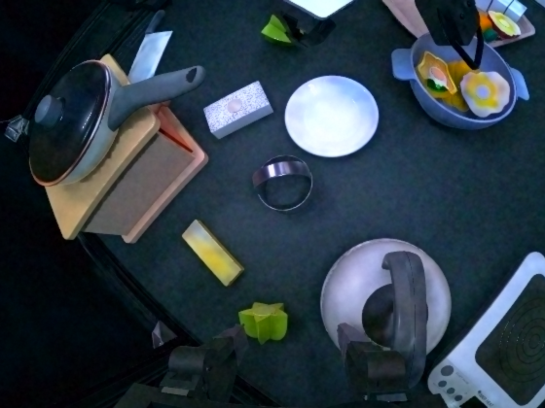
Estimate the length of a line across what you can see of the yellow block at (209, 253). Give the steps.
Physical size ≈ 2.8 cm
Edge pixels: (202, 261), (221, 243)
Size in the image = sqrt((221 - 202)^2 + (261 - 243)^2) = 26 px
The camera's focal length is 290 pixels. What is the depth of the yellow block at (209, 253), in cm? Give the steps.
Depth = focal length * physical size / size in the image = 290 * 2.8 / 26 = 31.2 cm
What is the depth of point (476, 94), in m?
0.24
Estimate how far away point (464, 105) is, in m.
0.26
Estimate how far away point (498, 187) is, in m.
0.27
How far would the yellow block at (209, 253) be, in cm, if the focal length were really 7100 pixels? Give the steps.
Depth = focal length * physical size / size in the image = 7100 * 2.8 / 26 = 764.6 cm
